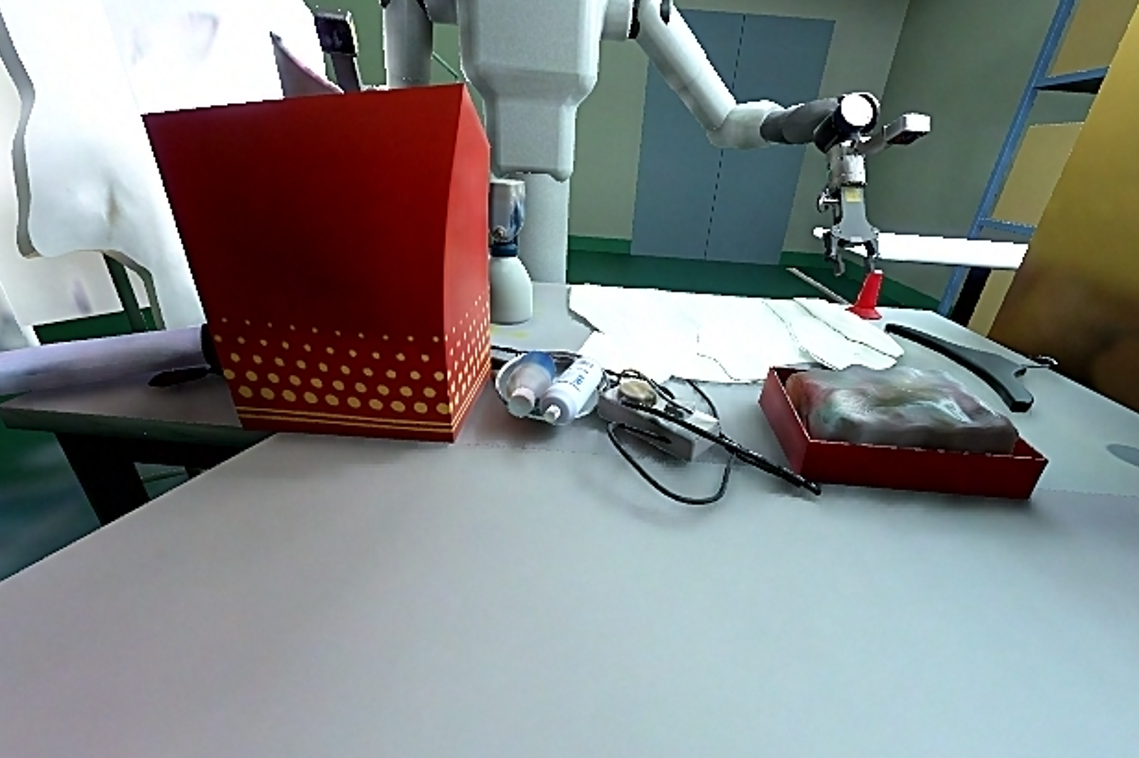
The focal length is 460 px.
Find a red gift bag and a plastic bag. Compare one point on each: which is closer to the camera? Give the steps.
Red gift bag: at (269, 195), depth ≈ 35.0 cm
Plastic bag: at (831, 394), depth ≈ 44.5 cm
Compare the depths: 35.0 < 44.5
Closer: red gift bag
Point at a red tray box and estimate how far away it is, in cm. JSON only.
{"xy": [971, 468], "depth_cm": 41.0}
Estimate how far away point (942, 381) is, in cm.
47.3
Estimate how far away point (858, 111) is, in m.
0.78
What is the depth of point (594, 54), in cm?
87.0
